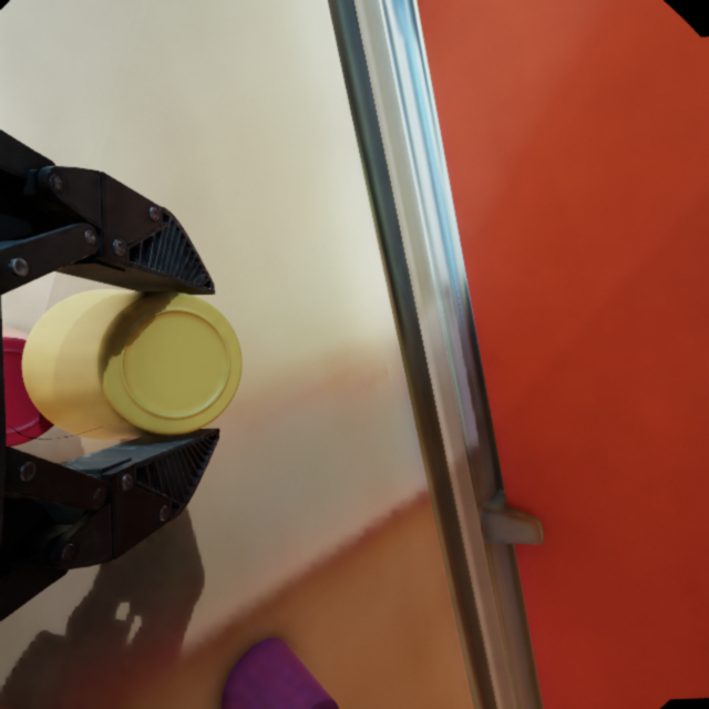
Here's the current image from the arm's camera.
Depth estimate for the surface at (158, 212), please. In cm, please. A rough figure will do. Leave out the unit.
15
Length of the straight line joining the surface at (271, 454) and the yellow plastic cup at pixel (178, 342)? In cm, please. A rough figure will do. Leave out the unit.
26
Can you measure the surface at (706, 650) to the surface at (647, 252)? In cm, please. A rough figure will do. Leave out the unit.
41
Length of the straight line joining the surface at (660, 59) and the surface at (158, 212)? In cm, please. A rough figure will do. Leave out the unit.
40
How far do you reckon the surface at (661, 342) is from the surface at (669, 636)? In cm, please. A rough figure will do. Leave out the unit.
32
Which is nearer to us in this shot, the yellow plastic cup at pixel (178, 342) or the surface at (669, 636)?
yellow plastic cup at pixel (178, 342)
